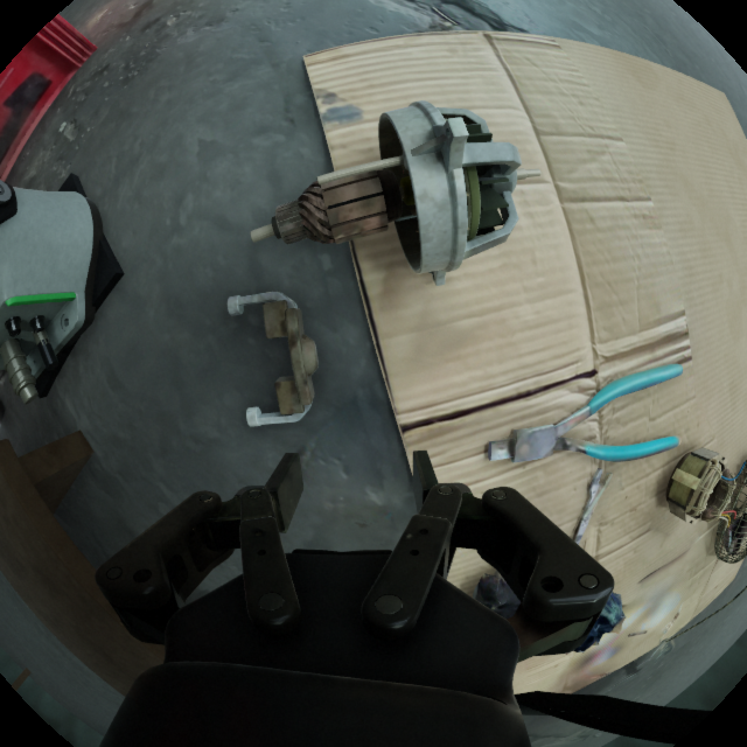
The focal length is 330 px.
Input: Which way to the wound stator at (709, 488) from the tool tip, left or right?
Output: right
Input: Which side would I find the spot at (731, 475) on relative to my fingers, left or right?
Output: right
Input: What about the teal handled pliers at (540, 440), within 30 centimetres of the jaw tips?
Output: yep
Input: gripper has to go right for the motor bracket at (283, 322)?
Output: nope
